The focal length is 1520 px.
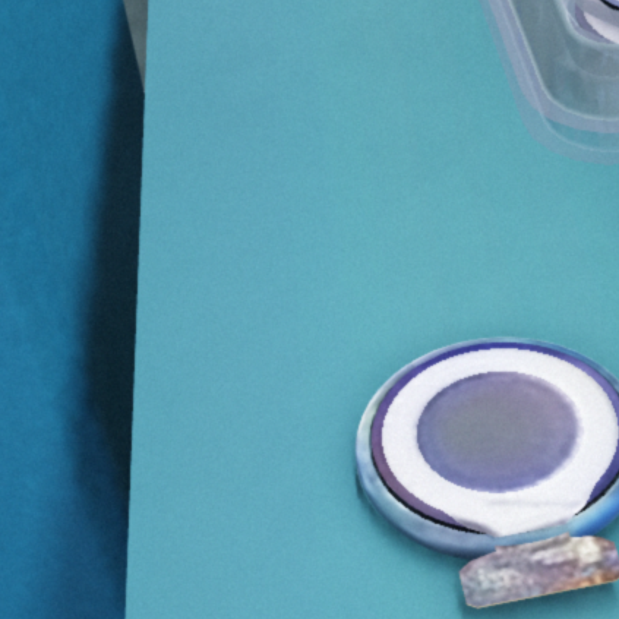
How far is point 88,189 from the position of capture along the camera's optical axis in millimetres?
633

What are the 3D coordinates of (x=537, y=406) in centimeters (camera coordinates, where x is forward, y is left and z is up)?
(25.9, -3.9, -1.7)

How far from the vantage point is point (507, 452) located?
25.2 cm

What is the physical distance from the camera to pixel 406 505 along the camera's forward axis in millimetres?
251

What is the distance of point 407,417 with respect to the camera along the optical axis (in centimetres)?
26.1

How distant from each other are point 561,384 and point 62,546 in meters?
0.479

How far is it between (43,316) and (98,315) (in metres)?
0.044

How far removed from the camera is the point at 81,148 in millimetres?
623

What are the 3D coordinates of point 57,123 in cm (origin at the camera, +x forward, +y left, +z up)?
(60.0, 9.6, 7.1)

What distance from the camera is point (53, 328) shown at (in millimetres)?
618

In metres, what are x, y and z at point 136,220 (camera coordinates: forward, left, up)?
(0.686, 0.076, 0.039)

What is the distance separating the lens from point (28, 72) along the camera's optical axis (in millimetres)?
573

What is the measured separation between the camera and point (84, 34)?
617mm

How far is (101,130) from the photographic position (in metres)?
0.641
